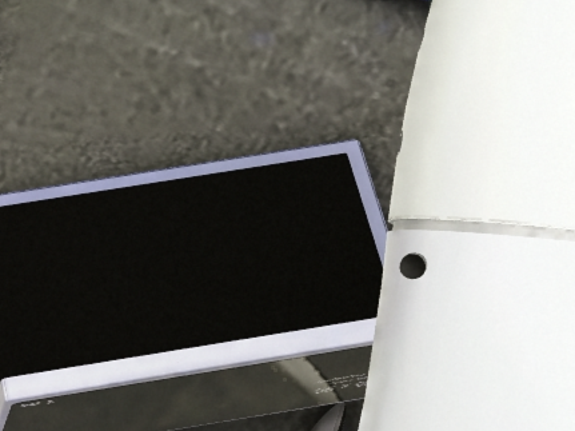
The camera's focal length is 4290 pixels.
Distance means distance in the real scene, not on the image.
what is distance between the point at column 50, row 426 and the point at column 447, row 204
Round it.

It comes to 2 ft.

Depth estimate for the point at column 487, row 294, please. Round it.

4 ft from the camera.

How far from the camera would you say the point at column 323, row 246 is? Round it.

The camera is 6 ft from the point at column 323, row 246.

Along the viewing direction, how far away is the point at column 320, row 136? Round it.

6 ft.

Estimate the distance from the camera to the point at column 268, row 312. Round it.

6 ft, roughly.

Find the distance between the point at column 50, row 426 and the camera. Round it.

It's 6 ft away.

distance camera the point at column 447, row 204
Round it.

I'd estimate 4 ft.

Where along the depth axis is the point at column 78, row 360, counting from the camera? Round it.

Looks like 6 ft.

